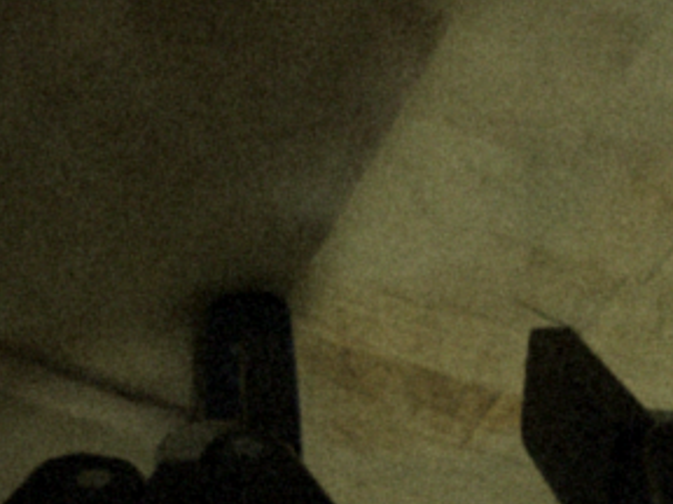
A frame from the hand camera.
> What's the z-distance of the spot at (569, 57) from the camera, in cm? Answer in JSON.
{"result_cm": 23}
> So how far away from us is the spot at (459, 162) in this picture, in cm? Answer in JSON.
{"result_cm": 24}
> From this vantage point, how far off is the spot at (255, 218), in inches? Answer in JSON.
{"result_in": 10}
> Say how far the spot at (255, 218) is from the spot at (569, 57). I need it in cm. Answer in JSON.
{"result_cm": 8}
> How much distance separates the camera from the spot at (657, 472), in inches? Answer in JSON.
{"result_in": 5}
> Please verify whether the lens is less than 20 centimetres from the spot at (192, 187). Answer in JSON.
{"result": false}
